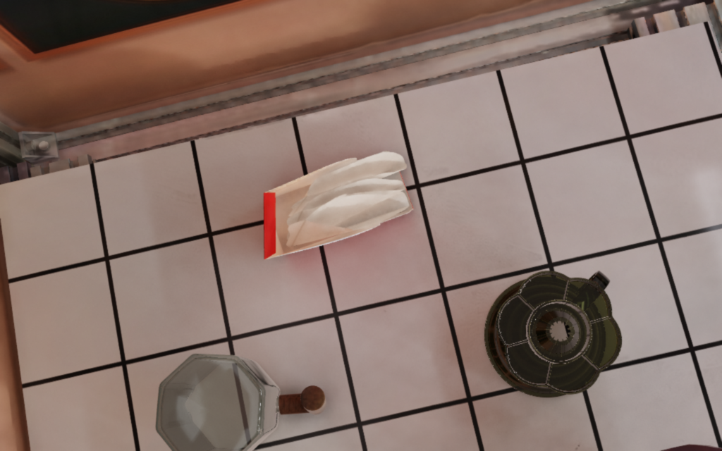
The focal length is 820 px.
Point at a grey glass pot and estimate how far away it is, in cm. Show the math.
Position in the image: (190, 407)
Edges: (157, 402), (326, 402)
Size in pixels = 326 - 157 = 169 px
Actual size: about 13.4 cm
Distance = focal length * actual size / size in pixels = 820 * 13.4 / 169 = 65.0 cm
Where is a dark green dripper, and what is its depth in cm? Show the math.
Position in the image: (574, 368)
Edges: (541, 271), (562, 395)
Size in pixels = sqrt((562 - 541)^2 + (395 - 271)^2) = 126 px
Actual size: about 10.0 cm
Distance = focal length * actual size / size in pixels = 820 * 10.0 / 126 = 65.1 cm
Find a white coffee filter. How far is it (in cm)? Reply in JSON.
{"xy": [358, 210], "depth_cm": 71.6}
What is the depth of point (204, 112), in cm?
85.8
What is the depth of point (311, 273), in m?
0.76
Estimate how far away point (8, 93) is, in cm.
76.2
